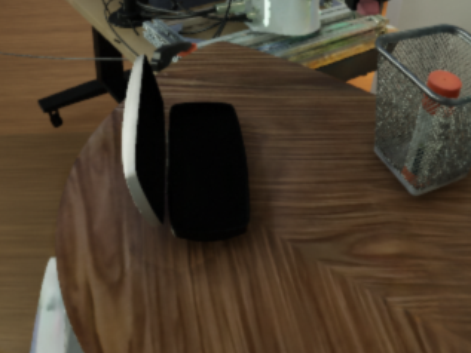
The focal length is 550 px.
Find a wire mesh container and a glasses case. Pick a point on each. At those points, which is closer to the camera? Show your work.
Wire mesh container: at (453, 169), depth ≈ 42.0 cm
Glasses case: at (198, 144), depth ≈ 49.0 cm
Comparison: 42.0 < 49.0
Closer: wire mesh container
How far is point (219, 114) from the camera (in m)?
0.51
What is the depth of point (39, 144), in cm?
212.1
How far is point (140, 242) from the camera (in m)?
0.41
